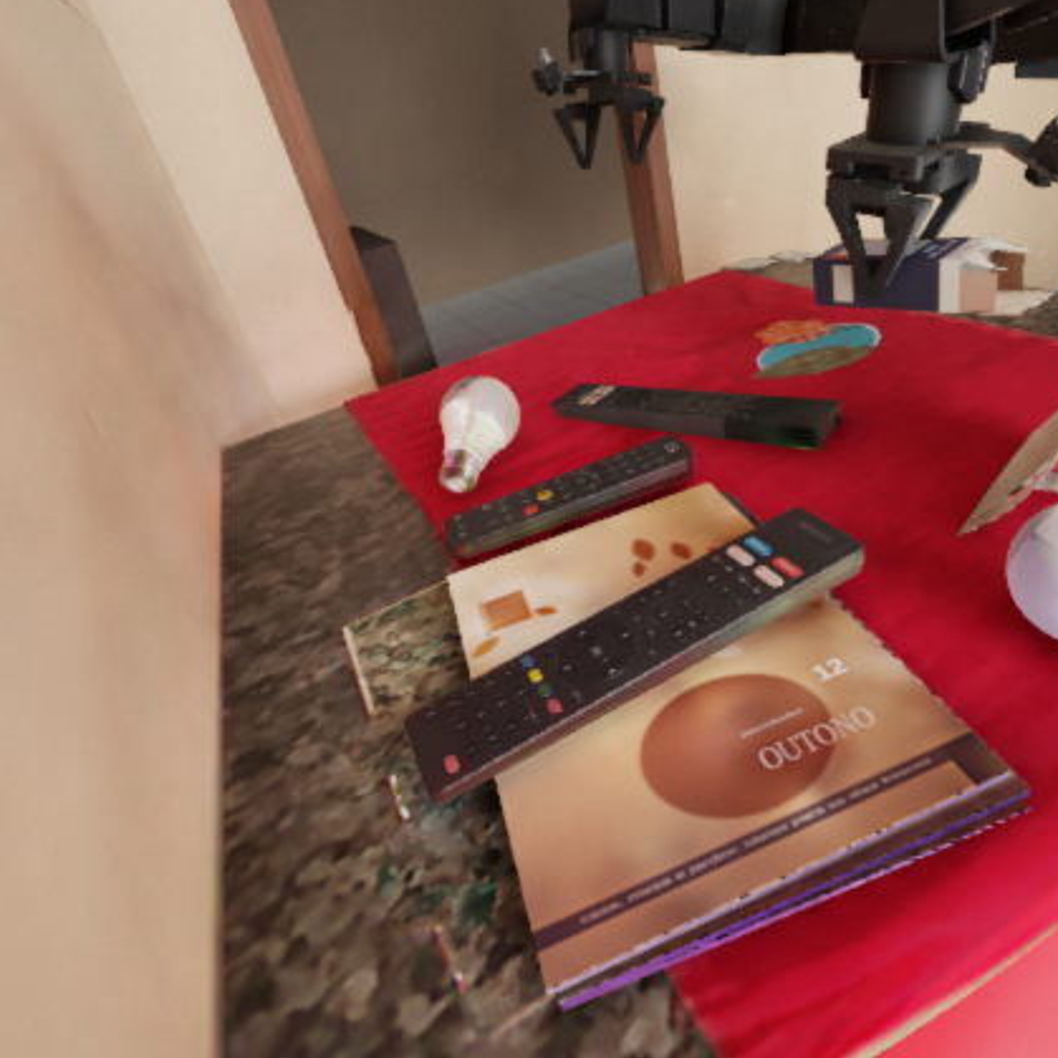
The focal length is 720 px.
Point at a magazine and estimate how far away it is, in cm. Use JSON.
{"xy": [781, 703], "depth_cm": 28.1}
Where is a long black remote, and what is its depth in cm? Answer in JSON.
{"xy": [672, 630], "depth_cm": 30.5}
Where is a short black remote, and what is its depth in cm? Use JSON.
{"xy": [503, 516], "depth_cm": 44.4}
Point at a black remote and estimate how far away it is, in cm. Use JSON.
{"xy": [731, 420], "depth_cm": 49.0}
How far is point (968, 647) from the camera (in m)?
0.299
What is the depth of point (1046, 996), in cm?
22.7
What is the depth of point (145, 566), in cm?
34.6
